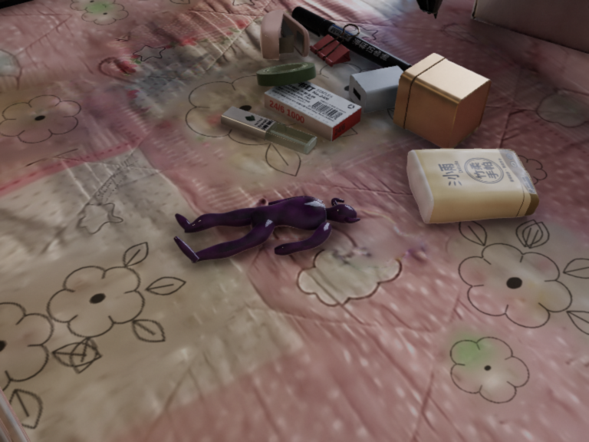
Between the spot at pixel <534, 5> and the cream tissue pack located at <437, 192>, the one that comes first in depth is the cream tissue pack located at <437, 192>.
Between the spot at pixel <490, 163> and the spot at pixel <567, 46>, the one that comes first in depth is the spot at pixel <490, 163>.
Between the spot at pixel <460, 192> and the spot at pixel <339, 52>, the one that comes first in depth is the spot at pixel <460, 192>.
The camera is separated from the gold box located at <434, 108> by 0.510 metres.
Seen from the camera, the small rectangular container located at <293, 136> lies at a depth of 0.522 metres.
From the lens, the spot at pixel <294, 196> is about 0.472 metres away.
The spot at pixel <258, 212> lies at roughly 0.454 metres from the camera.
